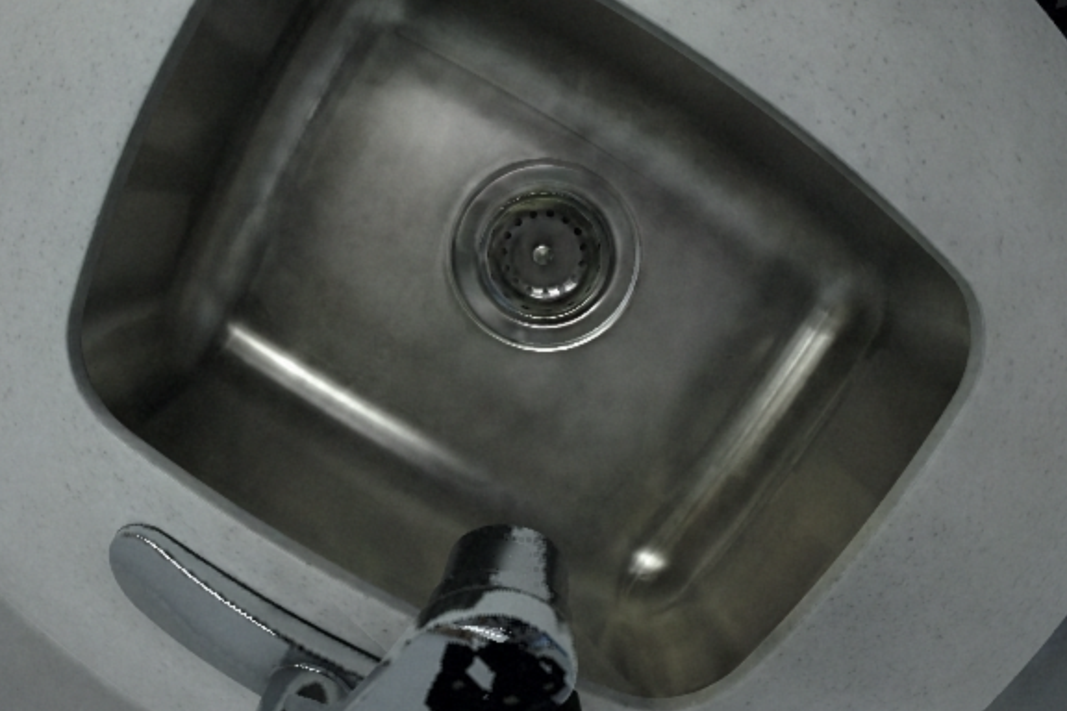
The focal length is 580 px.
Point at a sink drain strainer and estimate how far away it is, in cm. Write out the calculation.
Location: (539, 241)
Opposite edges: (480, 257), (609, 257)
Apparent size = 609 - 480 = 129 px
Real size ≈ 8.1 cm
Depth = focal length × real size / apparent size = 580 × 8.1 / 129 = 36.4 cm
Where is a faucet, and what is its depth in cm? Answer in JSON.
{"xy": [517, 619], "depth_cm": 7.1}
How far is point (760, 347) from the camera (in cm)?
36.7
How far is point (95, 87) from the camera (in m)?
0.188
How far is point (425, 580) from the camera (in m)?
0.289
